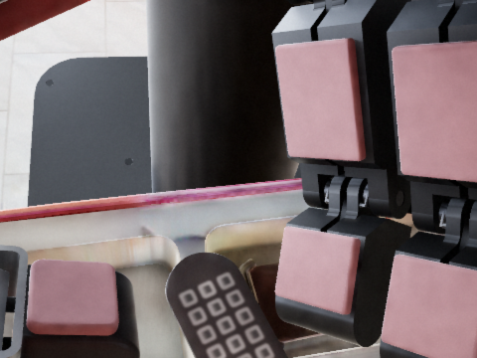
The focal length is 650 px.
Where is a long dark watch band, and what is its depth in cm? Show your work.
Position in the image: (206, 325)
Edges: (183, 336), (254, 297)
Span in pixels = sqrt((254 - 183)**2 + (336 - 297)**2) = 81 px
True span ~ 2.4 cm
Distance = focal length * true span / span in pixels = 650 * 2.4 / 81 = 19.3 cm
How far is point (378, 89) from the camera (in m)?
0.154
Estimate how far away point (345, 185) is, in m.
0.173
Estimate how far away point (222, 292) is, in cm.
19.5
